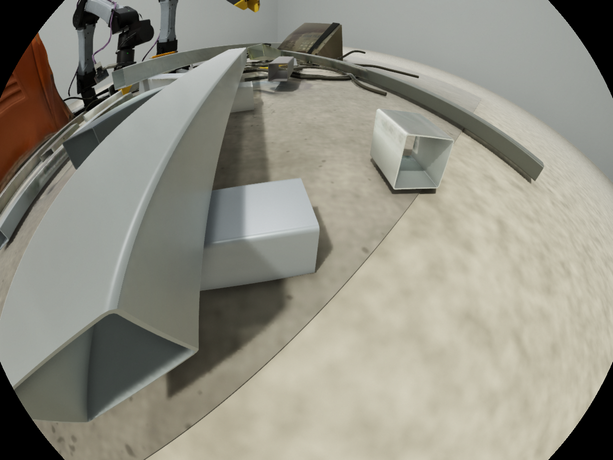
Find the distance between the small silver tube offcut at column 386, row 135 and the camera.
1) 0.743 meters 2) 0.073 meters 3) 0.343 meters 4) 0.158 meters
4)
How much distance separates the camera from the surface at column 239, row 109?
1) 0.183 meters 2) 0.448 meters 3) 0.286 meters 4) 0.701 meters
3)
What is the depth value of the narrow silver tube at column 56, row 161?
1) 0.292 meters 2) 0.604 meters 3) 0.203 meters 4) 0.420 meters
3)
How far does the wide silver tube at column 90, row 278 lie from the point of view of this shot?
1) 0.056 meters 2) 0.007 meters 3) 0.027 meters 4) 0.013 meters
3)
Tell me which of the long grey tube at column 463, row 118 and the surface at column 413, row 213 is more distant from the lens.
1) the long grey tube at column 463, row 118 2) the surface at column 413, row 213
1)
